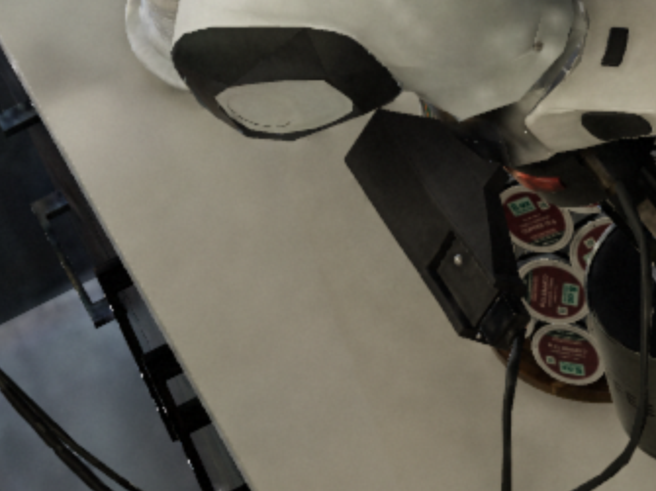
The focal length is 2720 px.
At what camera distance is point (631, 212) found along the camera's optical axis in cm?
126.1

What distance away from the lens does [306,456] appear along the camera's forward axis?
1.813m

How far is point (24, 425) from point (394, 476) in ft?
4.511

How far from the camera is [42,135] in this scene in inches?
109.21

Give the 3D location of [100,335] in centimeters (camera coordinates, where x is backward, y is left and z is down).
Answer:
(-316.8, 26.4, 10.5)

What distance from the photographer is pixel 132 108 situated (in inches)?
82.48

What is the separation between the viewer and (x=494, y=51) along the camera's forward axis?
4.024ft

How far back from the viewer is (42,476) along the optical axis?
3040 mm

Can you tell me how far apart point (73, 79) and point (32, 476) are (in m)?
0.996

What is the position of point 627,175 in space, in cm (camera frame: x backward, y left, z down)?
(-131.7, -14.5, -3.4)

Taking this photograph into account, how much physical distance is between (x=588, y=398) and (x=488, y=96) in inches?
22.05

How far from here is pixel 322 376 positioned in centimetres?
185.8

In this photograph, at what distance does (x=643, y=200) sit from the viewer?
1.330 meters

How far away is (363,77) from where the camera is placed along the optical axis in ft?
4.054

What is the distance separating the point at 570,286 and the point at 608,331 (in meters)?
0.262

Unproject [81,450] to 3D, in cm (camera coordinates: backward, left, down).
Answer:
(-136.9, 12.4, 10.3)
